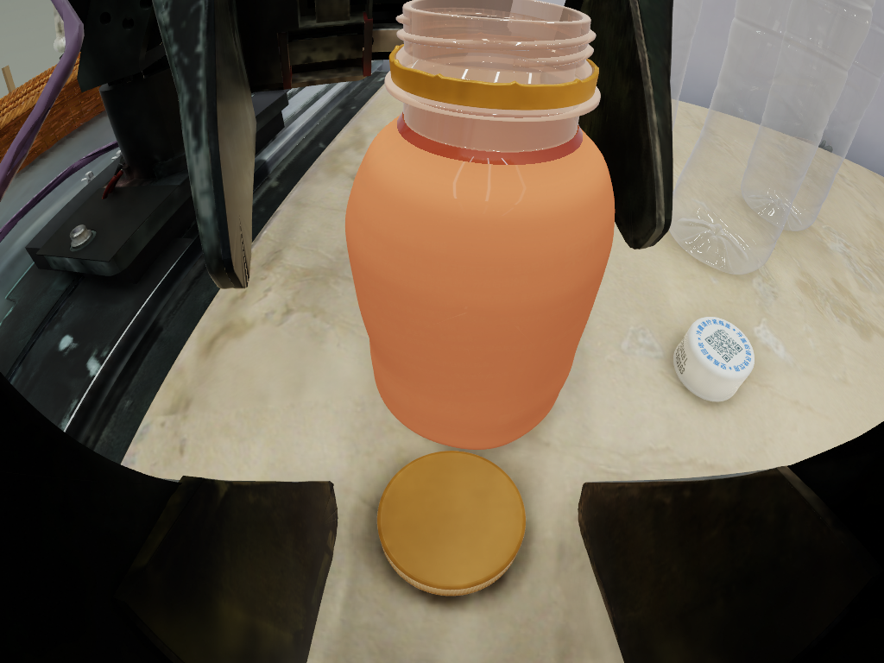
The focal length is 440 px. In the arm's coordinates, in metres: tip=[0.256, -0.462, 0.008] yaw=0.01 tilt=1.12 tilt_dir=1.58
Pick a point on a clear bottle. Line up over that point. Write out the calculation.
Clear bottle: at (787, 116)
Spot straight below the gripper: (458, 498)
Gap right in the image ≈ 0.129 m
Gap up in the image ≈ 0.102 m
Image right, in the arm's axes = (cos(yaw), sin(yaw)) = (cos(0.01), sin(0.01)) = (1.000, 0.010)
Image up, in the arm's axes = (-sin(yaw), cos(yaw)) = (-0.010, 1.000)
Move = gap right × image right + gap up × image up = 0.129 × (1.000, 0.010) + 0.102 × (-0.010, 1.000) = (0.128, 0.103) m
New position = tip + move = (0.256, -0.462) + (0.128, 0.103) = (0.384, -0.359) m
Length of the move = √(0.128² + 0.103²) = 0.164 m
Already lined up (within 0.02 m)? 0.164 ≥ 0.02, so no
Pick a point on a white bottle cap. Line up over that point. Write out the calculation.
White bottle cap: at (707, 352)
Spot straight below the gripper: (458, 498)
Gap right in the image ≈ 0.089 m
Gap up in the image ≈ 0.044 m
Image right, in the arm's axes = (cos(yaw), sin(yaw)) = (cos(0.01), sin(0.01)) = (1.000, 0.010)
Image up, in the arm's axes = (-sin(yaw), cos(yaw)) = (-0.010, 1.000)
Move = gap right × image right + gap up × image up = 0.089 × (1.000, 0.010) + 0.044 × (-0.010, 1.000) = (0.089, 0.045) m
New position = tip + move = (0.256, -0.462) + (0.089, 0.045) = (0.345, -0.417) m
Length of the move = √(0.089² + 0.045²) = 0.100 m
Already lined up (within 0.02 m)? 0.100 ≥ 0.02, so no
